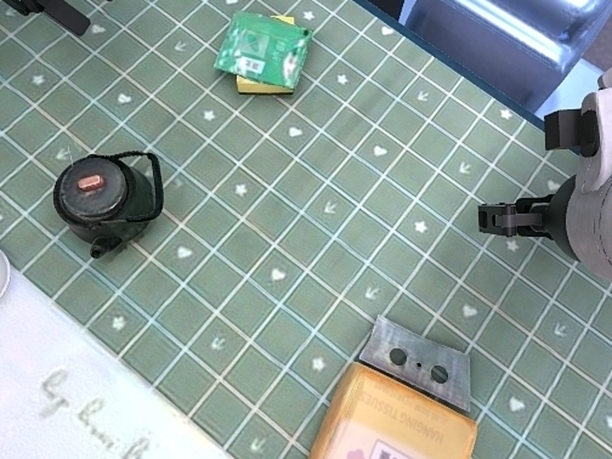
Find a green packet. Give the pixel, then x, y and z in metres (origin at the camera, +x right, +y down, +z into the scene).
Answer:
(284, 47), at (-0.026, -0.224, 0.592)

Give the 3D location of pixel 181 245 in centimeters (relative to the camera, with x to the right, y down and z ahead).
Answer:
(-14.0, 1.8, 55.5)

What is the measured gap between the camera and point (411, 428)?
0.451 metres

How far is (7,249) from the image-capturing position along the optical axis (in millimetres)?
550

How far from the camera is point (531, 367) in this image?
20.67 inches

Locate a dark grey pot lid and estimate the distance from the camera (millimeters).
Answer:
(107,182), 492 millimeters

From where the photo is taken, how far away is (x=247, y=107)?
60.6cm

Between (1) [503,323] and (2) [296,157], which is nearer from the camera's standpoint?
(1) [503,323]

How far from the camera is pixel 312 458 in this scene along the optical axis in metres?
0.477

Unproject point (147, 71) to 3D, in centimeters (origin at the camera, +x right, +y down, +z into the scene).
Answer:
(-19.9, -20.0, 61.7)

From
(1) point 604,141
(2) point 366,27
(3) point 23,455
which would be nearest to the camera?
(1) point 604,141

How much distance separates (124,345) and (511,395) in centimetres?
41.8

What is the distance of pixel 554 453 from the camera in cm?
50.1

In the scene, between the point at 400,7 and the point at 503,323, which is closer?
the point at 503,323

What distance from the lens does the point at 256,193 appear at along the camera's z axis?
1.886ft

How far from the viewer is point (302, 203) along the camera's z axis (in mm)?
573

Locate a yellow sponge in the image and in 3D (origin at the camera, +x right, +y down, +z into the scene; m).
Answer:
[243,83], at (-0.075, -0.177, 0.585)

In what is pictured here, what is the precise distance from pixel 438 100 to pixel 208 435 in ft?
1.571

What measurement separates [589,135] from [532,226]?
4.05 inches

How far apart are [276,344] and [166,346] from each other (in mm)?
115
